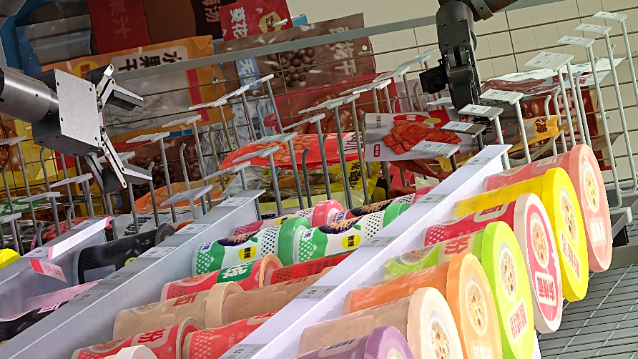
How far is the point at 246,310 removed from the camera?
112.35 inches

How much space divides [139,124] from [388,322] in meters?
2.601

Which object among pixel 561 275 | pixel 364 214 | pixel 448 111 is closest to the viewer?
pixel 561 275

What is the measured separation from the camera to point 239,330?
2733mm

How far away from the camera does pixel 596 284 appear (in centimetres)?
414.0

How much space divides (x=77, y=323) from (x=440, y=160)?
139.2 centimetres

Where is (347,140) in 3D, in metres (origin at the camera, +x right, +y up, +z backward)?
(0.041, 0.057, -4.461)

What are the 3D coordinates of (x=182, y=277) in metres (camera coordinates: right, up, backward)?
(-0.139, -0.100, -3.113)

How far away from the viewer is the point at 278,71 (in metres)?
4.956

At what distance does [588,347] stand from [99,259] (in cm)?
72.2

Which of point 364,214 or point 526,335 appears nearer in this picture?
point 526,335

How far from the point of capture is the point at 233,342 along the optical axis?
272.7 centimetres

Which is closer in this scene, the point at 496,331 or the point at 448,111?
the point at 496,331

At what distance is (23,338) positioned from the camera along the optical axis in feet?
8.820

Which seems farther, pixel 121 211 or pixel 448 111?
pixel 121 211

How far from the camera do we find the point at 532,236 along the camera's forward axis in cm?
288.8

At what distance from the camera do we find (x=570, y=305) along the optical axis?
404.2 cm

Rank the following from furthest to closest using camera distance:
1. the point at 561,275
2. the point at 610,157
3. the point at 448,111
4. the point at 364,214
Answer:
the point at 610,157 → the point at 448,111 → the point at 364,214 → the point at 561,275

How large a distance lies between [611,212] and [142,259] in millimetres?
1384

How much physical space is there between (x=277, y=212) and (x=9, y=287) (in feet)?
2.187

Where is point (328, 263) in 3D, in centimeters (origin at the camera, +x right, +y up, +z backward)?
(0.9, -8.2, -298.7)

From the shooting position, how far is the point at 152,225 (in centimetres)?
447.4

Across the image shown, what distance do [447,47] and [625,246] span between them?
486 millimetres
